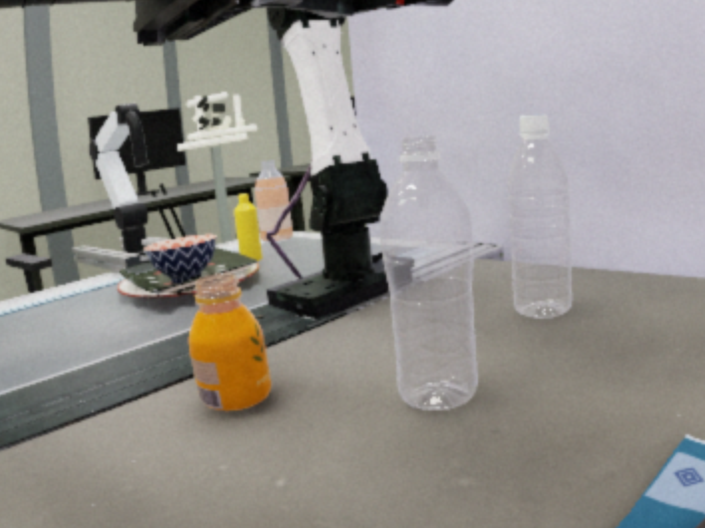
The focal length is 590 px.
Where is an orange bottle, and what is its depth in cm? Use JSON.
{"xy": [218, 363], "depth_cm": 45.1}
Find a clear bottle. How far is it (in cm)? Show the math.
Position in the image: (439, 212)
Endpoints: (424, 135), (432, 410)
Apparent size = √((432 − 424)² + (410 − 135)²) = 275 px
Actual size ≈ 20.4 cm
Distance from the camera = focal length × actual size / apparent size = 590 × 20.4 / 275 = 43.8 cm
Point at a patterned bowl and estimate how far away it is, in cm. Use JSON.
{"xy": [202, 248], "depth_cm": 80.2}
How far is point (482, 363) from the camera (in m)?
0.522
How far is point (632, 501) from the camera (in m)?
0.297
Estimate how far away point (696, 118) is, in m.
0.724
